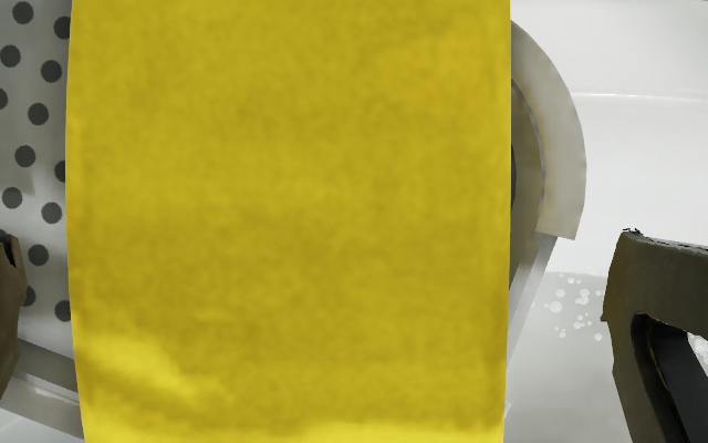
Prompt: Determine whether the spot at [462, 263] or the spot at [561, 257] is closer to the camera.
A: the spot at [462, 263]
B: the spot at [561, 257]
Response: A

Prompt: Identify the one closer to the camera: the spot at [284, 344] or the spot at [11, 394].
A: the spot at [284, 344]
B: the spot at [11, 394]
Response: A

Prompt: How far is the spot at [462, 263] to the spot at [312, 325]? A rough figure will do.
Response: 1 inch

Prompt: How far away from the viewer does the spot at [656, 441] sit?
A: 12 inches
B: 5 inches
C: 3 inches
D: 8 inches
Response: C

Prompt: Depth reading at the spot at [163, 146]?
A: 7 inches
B: 4 inches
C: 2 inches
D: 1 inch
Response: B

Prompt: Give an estimate of the distance between the spot at [284, 344] and the spot at [656, 441].
A: 4 inches
B: 13 inches
C: 7 inches
D: 2 inches
Response: D

Prompt: Depth to the spot at [312, 325], please.
A: 20 inches
B: 4 inches
C: 11 inches
D: 6 inches
Response: B

